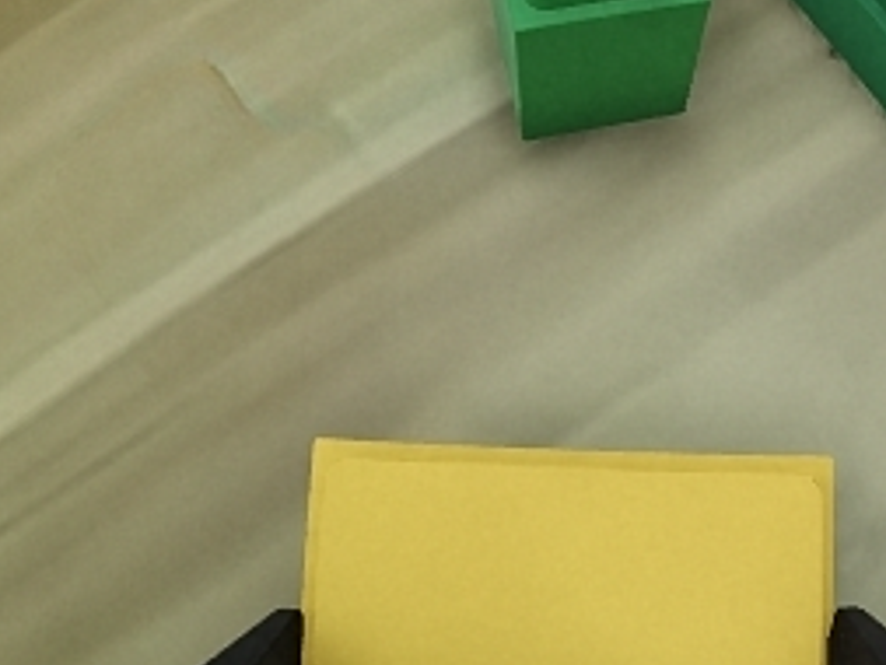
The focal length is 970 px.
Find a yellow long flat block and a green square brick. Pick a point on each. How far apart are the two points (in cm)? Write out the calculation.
Yellow long flat block: at (723, 586), depth ~ 10.6 cm
Green square brick: at (600, 36), depth ~ 15.0 cm
Difference in the image plane ~ 7.7 cm
Depth difference = 15.0 - 10.6 = 4.4 cm
Total distance = sqrt(difference in the image plane**2 + depth difference**2) = sqrt(7.7**2 + 4.4**2) = 8.9 cm
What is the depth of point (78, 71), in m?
0.189
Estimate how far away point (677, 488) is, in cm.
10.9
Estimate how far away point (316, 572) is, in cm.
10.7
